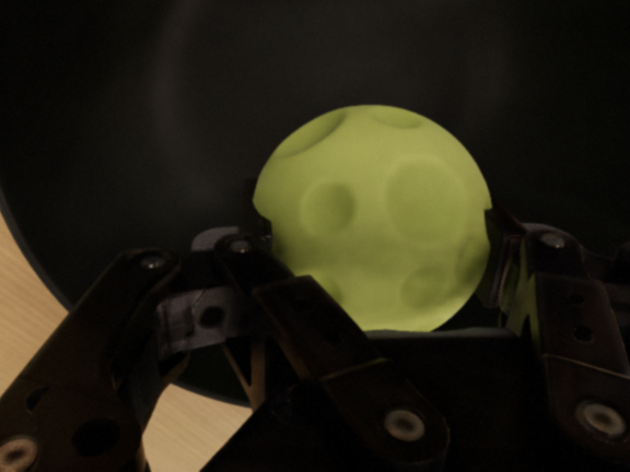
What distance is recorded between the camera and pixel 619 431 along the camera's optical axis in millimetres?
68

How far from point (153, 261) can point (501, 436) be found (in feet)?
0.222

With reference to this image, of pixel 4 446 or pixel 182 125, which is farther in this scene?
pixel 182 125

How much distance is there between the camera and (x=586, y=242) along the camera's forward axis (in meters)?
0.161

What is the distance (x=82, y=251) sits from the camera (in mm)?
142

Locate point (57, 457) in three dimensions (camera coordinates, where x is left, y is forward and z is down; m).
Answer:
(0.032, 0.064, 0.028)

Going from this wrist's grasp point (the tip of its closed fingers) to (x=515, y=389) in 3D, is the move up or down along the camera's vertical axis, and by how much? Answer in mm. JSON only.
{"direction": "down", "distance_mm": 33}

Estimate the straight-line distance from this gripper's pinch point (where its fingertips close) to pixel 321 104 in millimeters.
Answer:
41

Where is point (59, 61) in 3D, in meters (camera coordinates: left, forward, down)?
(0.066, 0.132, -0.045)

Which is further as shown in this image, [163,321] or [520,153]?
[520,153]

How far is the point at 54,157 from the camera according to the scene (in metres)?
0.136

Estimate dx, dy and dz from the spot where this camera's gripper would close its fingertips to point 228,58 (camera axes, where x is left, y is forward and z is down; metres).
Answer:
(0.040, 0.005, -0.048)

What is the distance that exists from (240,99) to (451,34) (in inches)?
2.85

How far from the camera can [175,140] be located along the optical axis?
17.6 centimetres

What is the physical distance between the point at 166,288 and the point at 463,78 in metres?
0.130

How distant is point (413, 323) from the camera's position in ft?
0.417

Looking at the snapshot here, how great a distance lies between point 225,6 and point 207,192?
6.2 centimetres

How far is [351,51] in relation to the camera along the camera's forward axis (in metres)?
0.174

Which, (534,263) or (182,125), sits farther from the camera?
(182,125)

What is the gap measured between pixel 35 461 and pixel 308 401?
37 mm

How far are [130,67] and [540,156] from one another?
133 mm

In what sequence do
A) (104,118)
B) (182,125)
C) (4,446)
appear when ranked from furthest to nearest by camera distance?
(182,125), (104,118), (4,446)

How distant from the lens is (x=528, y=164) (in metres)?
0.179

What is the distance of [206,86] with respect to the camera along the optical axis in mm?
172

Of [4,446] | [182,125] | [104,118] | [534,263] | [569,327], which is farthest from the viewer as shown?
[182,125]

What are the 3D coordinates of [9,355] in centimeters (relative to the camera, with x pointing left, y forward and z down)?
(13.0, 21.4, 5.1)

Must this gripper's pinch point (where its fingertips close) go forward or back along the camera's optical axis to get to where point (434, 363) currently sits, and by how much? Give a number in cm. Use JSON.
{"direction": "back", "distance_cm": 7.8}
